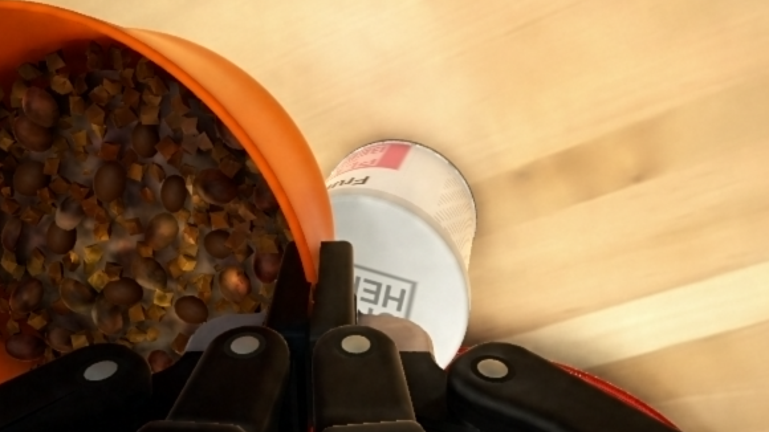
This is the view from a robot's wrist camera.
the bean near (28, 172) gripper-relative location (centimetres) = left by 7.3, up by 1.6, forward by 2.7
